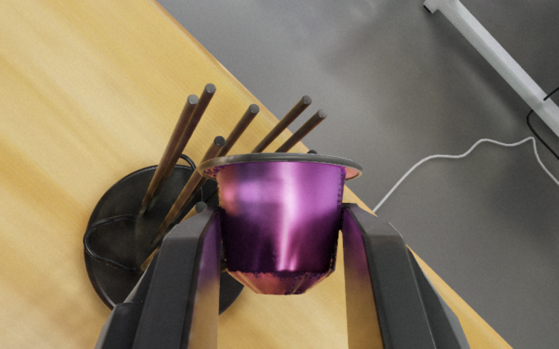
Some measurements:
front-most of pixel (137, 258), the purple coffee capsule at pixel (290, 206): The purple coffee capsule at pixel (290, 206).
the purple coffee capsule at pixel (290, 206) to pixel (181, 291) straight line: 3.3 cm.
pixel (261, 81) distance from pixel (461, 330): 121.8 cm.
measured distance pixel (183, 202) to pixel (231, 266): 12.0 cm.
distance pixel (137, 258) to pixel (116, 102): 11.2 cm.
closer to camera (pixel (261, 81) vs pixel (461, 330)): Pixel (461, 330).
